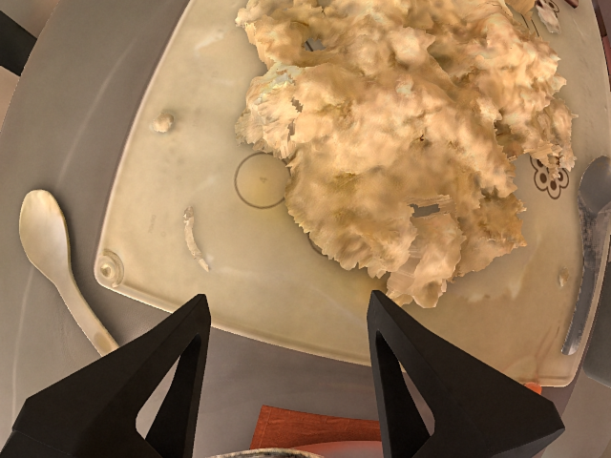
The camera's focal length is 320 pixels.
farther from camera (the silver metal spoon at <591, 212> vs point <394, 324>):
The silver metal spoon at <591, 212>
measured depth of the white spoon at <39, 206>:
23.0 centimeters
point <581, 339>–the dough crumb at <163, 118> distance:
47.1 centimeters
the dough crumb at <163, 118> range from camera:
23.1 centimeters
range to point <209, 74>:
23.8 centimeters
